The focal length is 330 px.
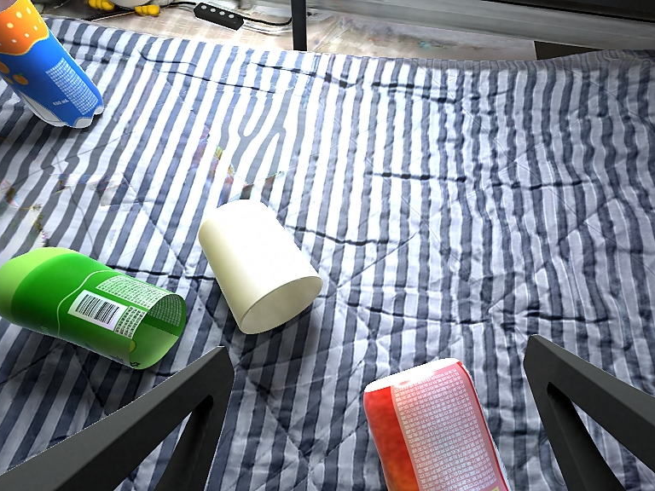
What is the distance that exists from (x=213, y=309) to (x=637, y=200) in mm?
443

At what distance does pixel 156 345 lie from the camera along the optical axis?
0.30 meters

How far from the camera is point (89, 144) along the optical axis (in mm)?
401

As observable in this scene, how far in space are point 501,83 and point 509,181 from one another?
13.9 centimetres

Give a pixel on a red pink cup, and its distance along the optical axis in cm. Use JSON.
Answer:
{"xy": [419, 450], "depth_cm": 18.8}

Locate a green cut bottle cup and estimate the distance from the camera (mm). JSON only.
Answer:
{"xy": [100, 295], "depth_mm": 264}

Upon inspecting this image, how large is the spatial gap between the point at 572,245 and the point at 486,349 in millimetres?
149

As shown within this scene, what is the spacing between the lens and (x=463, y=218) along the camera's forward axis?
328 mm

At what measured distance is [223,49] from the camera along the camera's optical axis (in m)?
0.45

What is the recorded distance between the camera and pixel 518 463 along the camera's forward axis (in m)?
0.24

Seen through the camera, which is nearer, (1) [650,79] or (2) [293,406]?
(2) [293,406]

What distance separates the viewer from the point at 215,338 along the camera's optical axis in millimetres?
303

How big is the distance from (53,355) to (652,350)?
0.52 metres

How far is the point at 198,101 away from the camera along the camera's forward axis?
16.67 inches

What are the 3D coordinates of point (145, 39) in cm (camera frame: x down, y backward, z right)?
(-27.1, -46.5, -23.3)

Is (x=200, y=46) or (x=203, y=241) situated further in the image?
(x=200, y=46)

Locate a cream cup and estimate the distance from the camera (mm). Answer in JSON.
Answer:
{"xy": [233, 235], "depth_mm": 266}

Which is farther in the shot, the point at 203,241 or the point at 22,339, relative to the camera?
the point at 22,339

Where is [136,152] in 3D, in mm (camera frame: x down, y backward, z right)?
(-104, -395, -207)

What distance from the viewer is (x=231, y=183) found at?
14.55 inches
